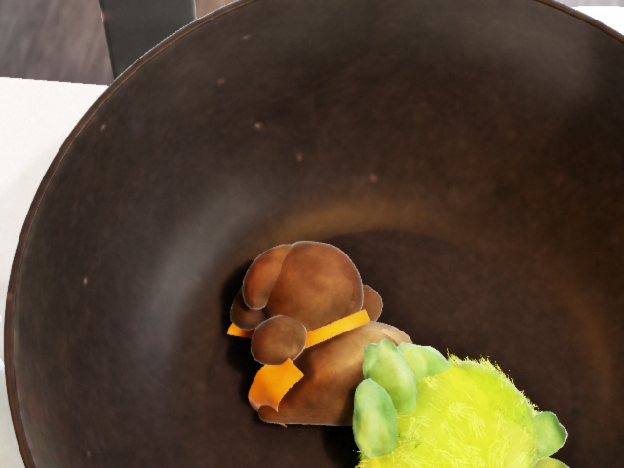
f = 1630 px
The segment joining the surface at x=384, y=94 and the brown plush toy at x=278, y=303 has a length of 61 mm.
The surface at x=67, y=239 and the surface at x=255, y=163 are 61 mm apart.
In camera coordinates, the surface at x=161, y=248 has a depth of 400 mm.
In camera coordinates, the brown plush toy at x=278, y=303 has a depth of 386 mm.
In camera coordinates, the surface at x=384, y=94 has a depth of 407 mm.
The range from the camera to the surface at x=220, y=168 is 405 mm.
The z-distance from the camera to the surface at x=67, y=239 is 369 mm.
